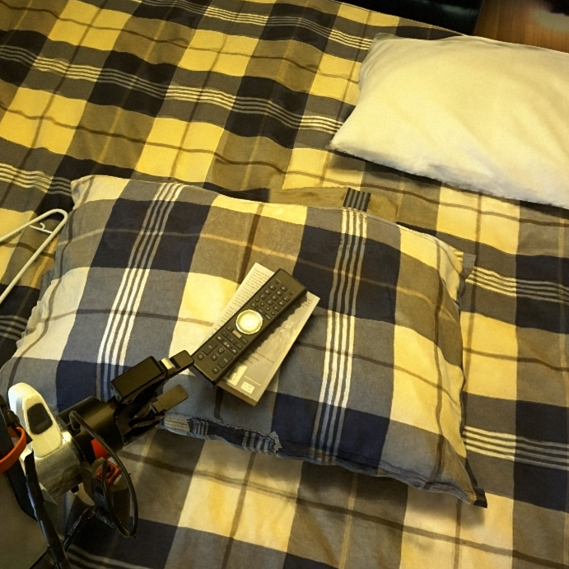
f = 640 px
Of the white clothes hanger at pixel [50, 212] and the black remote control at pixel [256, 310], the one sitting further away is the white clothes hanger.
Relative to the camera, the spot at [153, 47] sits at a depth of 146 cm.
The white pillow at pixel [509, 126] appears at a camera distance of 124 cm.
